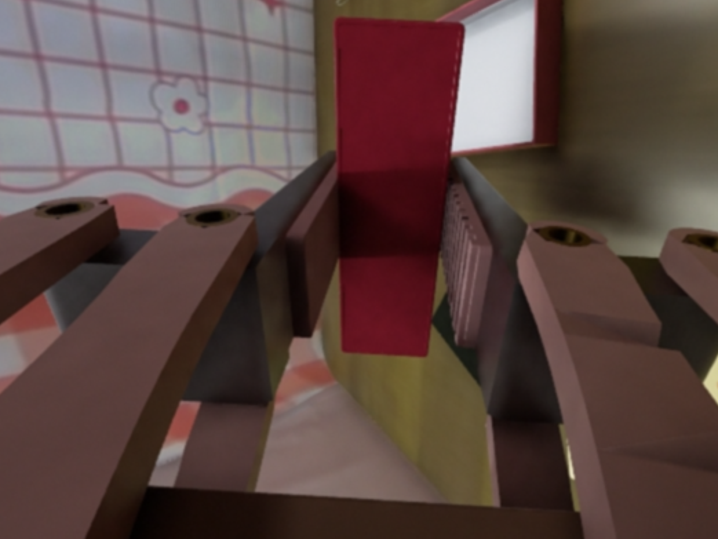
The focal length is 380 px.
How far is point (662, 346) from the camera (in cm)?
4.7
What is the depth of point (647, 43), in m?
0.17
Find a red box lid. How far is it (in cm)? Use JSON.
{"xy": [375, 108], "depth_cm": 7.8}
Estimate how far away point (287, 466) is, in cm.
38.9
